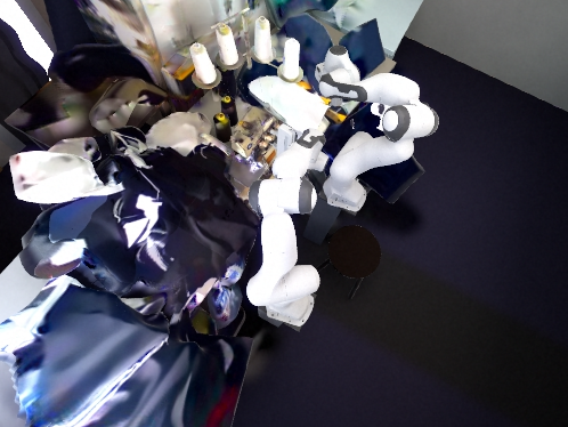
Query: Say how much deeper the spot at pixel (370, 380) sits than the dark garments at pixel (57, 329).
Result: Around 0.91 metres.
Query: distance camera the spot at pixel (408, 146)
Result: Around 1.15 metres.
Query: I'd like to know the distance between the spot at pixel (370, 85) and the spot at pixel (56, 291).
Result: Around 1.31 metres.
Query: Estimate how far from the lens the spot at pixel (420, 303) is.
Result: Around 2.29 metres.
